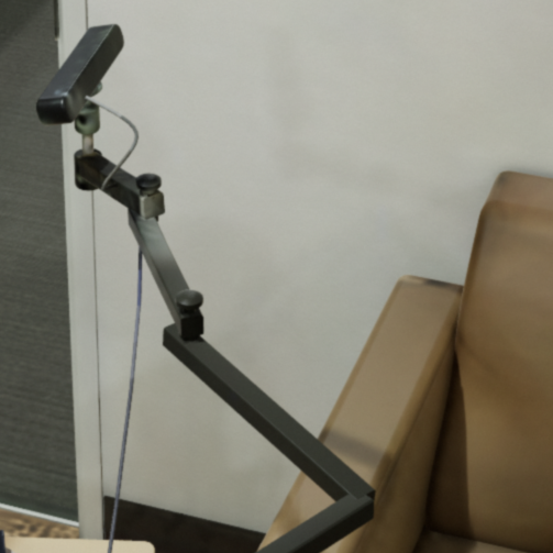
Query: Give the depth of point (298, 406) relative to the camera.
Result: 2.93 m.
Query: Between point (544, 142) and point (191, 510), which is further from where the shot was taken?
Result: Point (191, 510).
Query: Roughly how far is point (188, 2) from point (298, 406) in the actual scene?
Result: 0.65 m.
